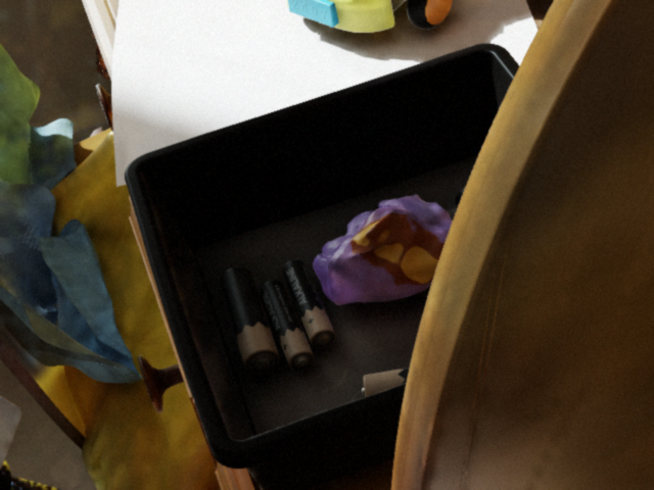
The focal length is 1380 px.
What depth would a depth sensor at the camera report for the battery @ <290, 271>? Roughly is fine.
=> roughly 22 in
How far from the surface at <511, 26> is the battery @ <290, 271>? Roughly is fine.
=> roughly 8 in
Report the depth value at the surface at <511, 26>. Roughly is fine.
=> roughly 27 in
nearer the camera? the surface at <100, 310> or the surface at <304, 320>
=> the surface at <304, 320>
